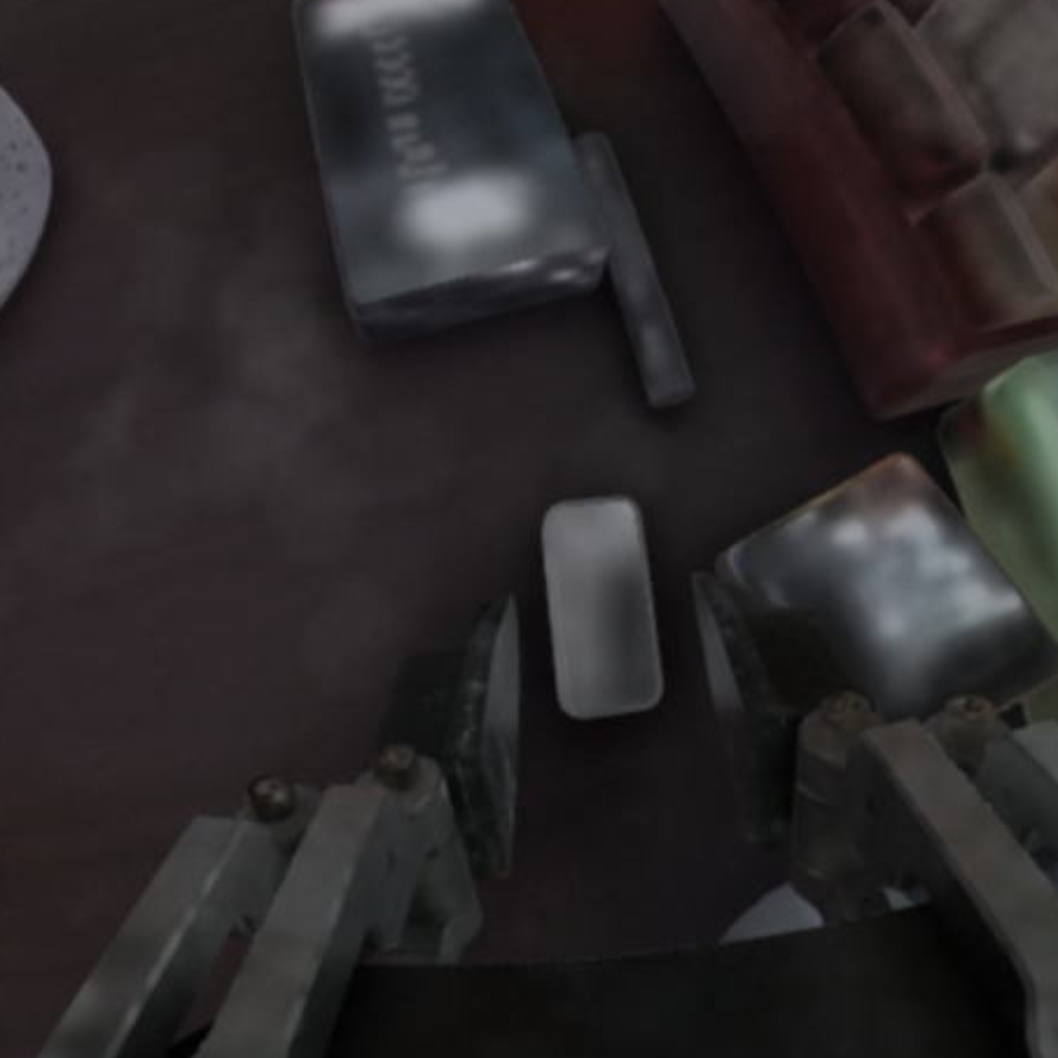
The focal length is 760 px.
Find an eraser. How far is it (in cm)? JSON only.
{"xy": [601, 559], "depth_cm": 14.4}
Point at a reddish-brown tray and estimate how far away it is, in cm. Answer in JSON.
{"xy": [855, 253], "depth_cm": 15.1}
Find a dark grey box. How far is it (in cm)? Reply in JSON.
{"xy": [475, 237], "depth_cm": 15.2}
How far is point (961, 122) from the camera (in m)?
0.127
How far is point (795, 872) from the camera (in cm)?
7.7
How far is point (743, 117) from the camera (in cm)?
17.7
